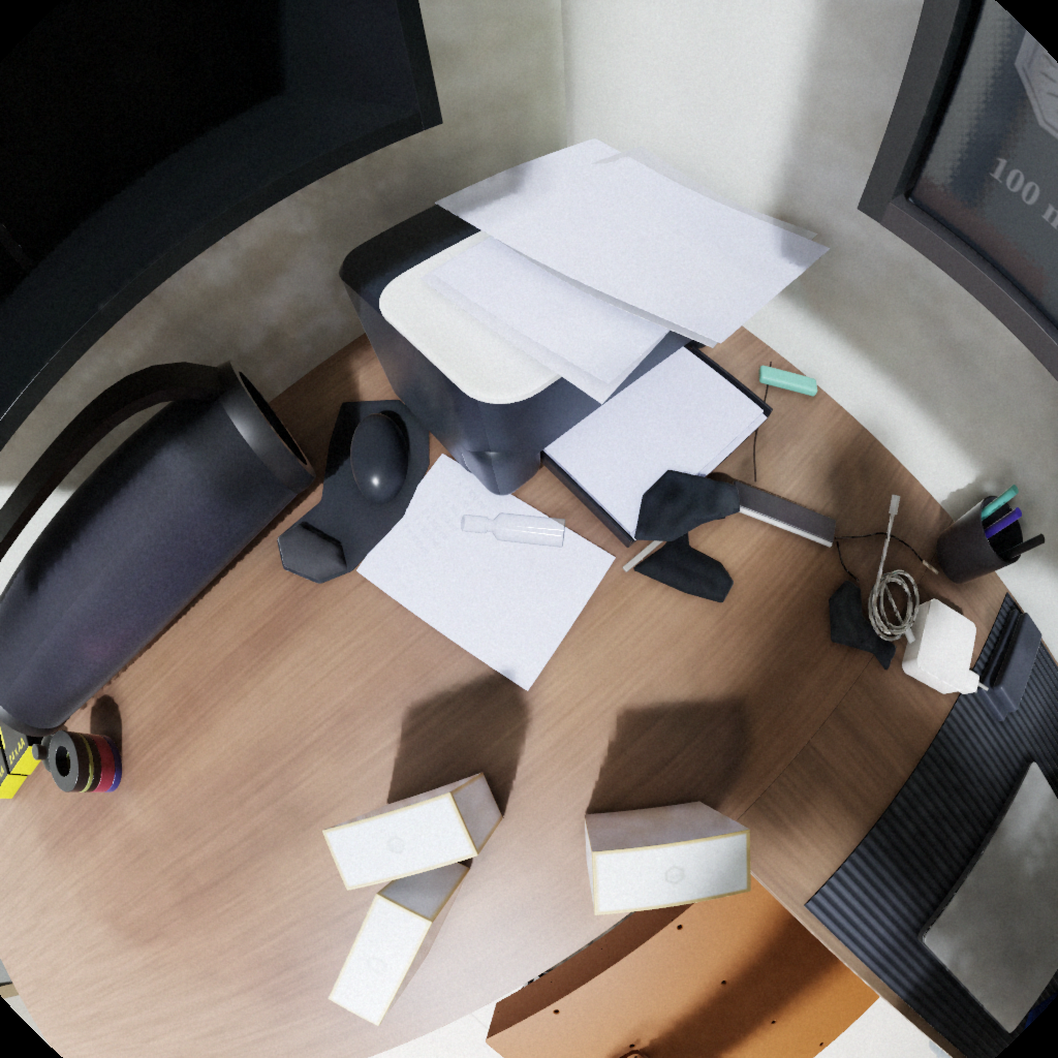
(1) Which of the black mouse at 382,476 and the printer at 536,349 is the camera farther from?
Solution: The black mouse.
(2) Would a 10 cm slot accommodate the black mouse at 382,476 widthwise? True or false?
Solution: True.
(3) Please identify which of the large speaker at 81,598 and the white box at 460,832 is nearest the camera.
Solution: The white box.
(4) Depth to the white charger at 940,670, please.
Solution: 34.2 cm.
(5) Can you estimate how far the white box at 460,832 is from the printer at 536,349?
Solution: 30.5 cm.
